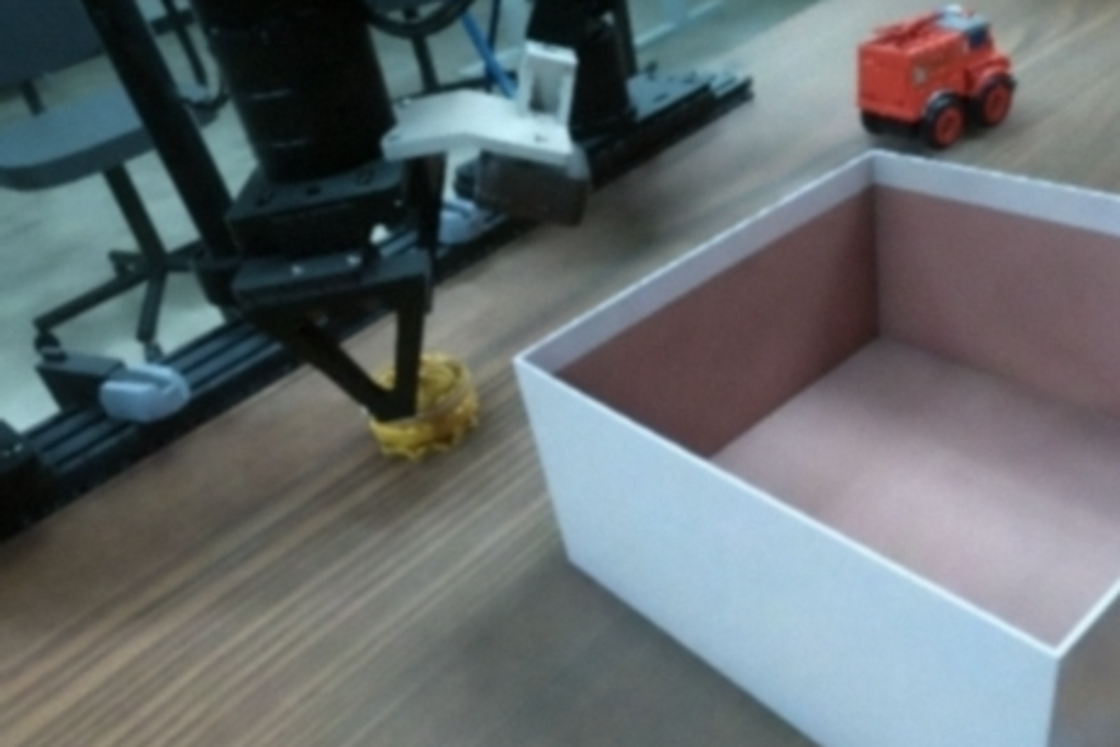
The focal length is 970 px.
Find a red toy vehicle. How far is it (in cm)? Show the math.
Position in the image: (928, 52)
Opposite edges: (855, 105), (1007, 59)
Apparent size = sqrt((1007 - 855)^2 + (105 - 59)^2) = 159 px
True size ≈ 9.8 cm
Depth = focal length * true size / apparent size = 970 * 9.8 / 159 = 59.8 cm
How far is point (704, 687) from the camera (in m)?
0.310
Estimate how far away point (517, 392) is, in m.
0.470
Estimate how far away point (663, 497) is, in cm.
28.1
